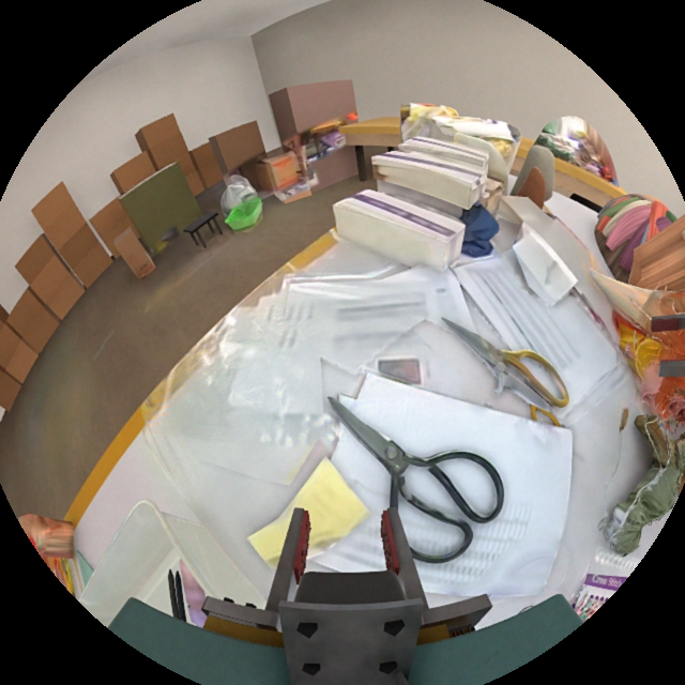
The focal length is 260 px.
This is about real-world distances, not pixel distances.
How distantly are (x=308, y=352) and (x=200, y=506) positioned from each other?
256mm

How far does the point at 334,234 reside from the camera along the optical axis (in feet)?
1.707

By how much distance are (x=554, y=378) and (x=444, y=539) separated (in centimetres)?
24.6

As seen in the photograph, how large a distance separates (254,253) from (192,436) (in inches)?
67.24

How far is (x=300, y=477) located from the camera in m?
0.255

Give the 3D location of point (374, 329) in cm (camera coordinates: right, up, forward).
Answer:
(4.4, 1.9, 35.4)

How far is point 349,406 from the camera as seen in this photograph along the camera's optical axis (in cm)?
29.4

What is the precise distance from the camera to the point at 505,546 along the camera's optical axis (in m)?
0.168

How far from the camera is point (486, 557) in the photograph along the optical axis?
0.549 feet

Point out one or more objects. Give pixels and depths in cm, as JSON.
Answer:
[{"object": "black scissors", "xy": [381, 446], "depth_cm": 25.4}, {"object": "folded paper", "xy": [550, 285], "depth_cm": 34.1}, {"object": "printed paper", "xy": [572, 350], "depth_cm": 28.0}, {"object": "gold handled scissors", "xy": [474, 343], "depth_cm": 31.1}, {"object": "printed sheet", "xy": [530, 527], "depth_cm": 17.2}, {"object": "clear plastic bags", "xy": [259, 395], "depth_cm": 32.1}]

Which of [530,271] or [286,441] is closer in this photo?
[286,441]

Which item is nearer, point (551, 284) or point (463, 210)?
point (551, 284)

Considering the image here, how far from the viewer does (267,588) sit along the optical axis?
0.178m

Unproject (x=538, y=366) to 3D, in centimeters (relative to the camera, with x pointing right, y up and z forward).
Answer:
(27.1, -3.3, 27.9)

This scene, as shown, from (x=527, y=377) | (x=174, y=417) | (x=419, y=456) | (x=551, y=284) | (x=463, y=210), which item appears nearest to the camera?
(x=419, y=456)

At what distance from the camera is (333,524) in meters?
0.215

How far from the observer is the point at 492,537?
178mm

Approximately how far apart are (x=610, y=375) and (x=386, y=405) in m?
0.377
